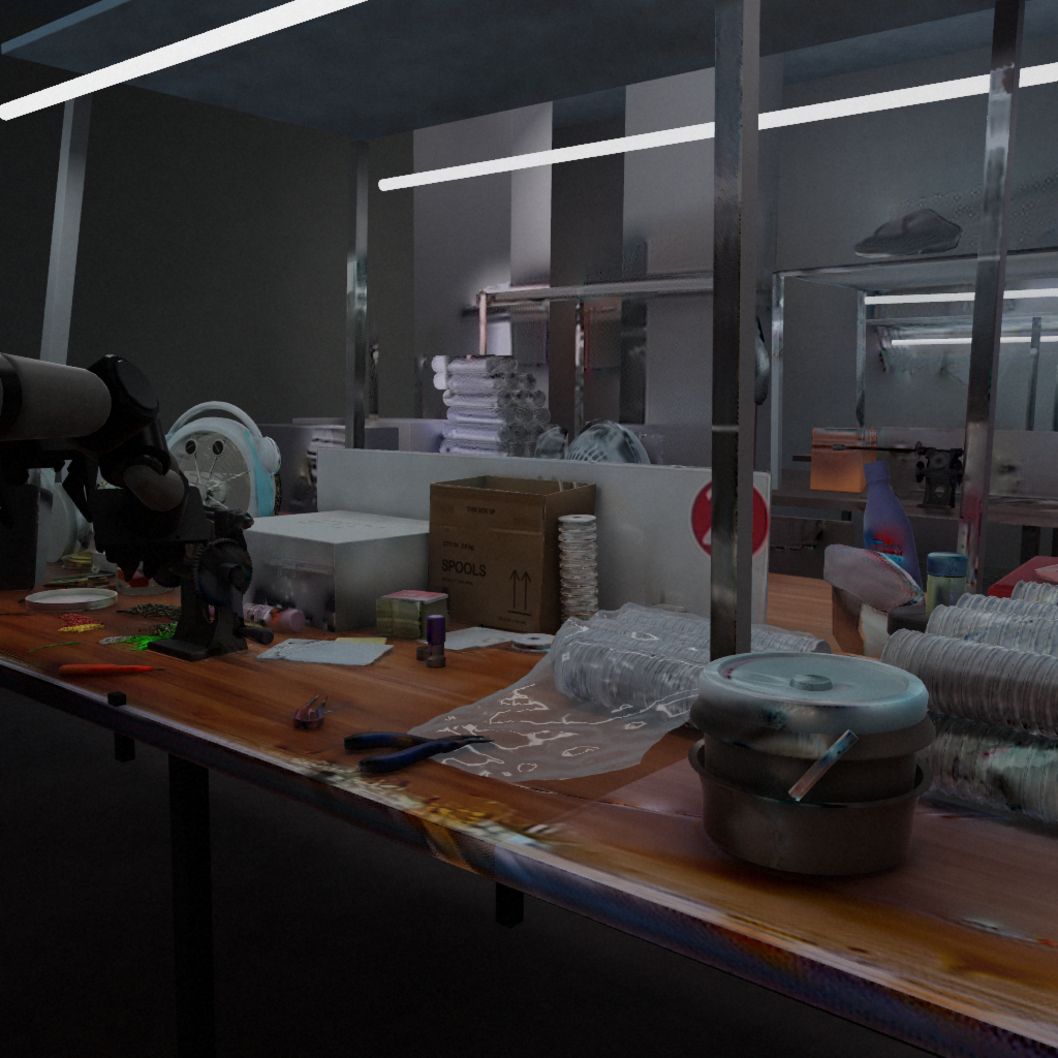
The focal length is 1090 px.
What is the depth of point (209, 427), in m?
1.713
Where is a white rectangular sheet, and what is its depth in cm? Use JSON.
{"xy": [356, 652], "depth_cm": 123.9}
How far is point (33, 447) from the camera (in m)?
1.216
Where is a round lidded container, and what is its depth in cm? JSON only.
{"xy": [883, 779], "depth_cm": 67.4}
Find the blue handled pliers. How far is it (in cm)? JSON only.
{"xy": [409, 753], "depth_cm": 87.2}
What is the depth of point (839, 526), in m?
2.028
